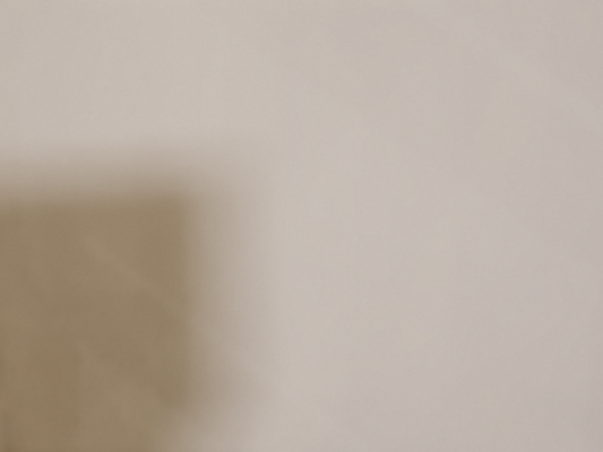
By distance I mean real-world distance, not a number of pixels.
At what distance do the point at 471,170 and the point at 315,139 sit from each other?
1.4 centimetres

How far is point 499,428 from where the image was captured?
0.285ft

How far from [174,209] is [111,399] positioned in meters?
0.03

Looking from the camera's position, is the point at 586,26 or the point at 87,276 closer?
the point at 586,26

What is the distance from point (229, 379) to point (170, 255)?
1.6 cm

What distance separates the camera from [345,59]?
74 mm

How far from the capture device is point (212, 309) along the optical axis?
0.09m

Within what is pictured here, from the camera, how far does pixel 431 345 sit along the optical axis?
0.09 metres

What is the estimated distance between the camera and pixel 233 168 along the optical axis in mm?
82

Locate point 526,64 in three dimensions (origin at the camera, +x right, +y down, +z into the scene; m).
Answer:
(0.018, -0.013, 0.070)

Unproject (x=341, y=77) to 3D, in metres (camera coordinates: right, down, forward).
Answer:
(0.003, -0.013, 0.075)

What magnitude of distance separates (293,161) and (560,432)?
0.123 ft

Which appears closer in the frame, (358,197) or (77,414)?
(358,197)

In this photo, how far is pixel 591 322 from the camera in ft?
0.26

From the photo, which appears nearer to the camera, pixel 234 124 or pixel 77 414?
pixel 234 124

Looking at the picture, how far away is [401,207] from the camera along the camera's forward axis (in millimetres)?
79

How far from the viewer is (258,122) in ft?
0.26

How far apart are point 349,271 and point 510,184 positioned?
18mm

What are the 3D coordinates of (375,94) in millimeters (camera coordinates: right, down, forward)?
(6, -11, 75)

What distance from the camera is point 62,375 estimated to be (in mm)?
103
